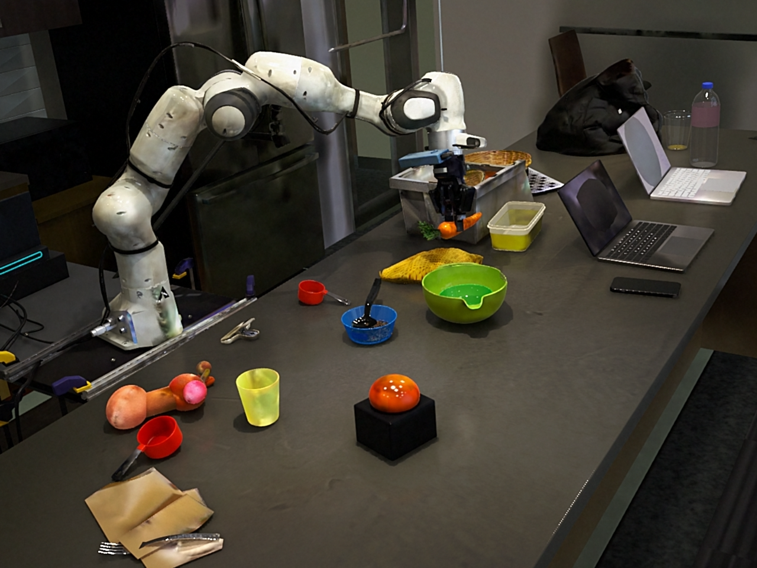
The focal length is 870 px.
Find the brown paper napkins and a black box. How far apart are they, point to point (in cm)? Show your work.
Brown paper napkins: at (151, 496), depth ≈ 139.7 cm
Black box: at (400, 429), depth ≈ 143.5 cm
Offset across the image ≈ 41.4 cm
Depth offset = 143.5 - 139.7 = 3.8 cm
Straight-line distance = √(offset across the image² + depth offset²) = √(41.4² + 3.8²) = 41.6 cm
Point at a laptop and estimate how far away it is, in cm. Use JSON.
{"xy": [631, 244], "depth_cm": 221.9}
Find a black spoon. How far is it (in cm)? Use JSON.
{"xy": [374, 288], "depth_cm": 197.9}
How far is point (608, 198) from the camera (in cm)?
232.9
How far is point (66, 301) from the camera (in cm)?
237.7
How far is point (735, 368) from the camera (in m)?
3.421
